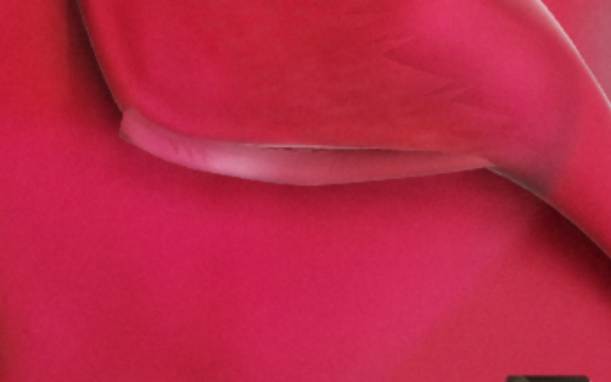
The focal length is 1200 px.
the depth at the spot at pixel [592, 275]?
approximately 19.2 centimetres
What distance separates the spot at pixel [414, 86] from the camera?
approximately 15.4 centimetres
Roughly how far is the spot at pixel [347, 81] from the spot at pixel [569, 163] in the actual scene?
approximately 3.2 centimetres
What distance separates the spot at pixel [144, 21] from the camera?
approximately 16.0 centimetres
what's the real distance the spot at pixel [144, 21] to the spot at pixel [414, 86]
approximately 3.7 centimetres
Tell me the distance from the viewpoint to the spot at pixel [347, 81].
approximately 15.4 centimetres
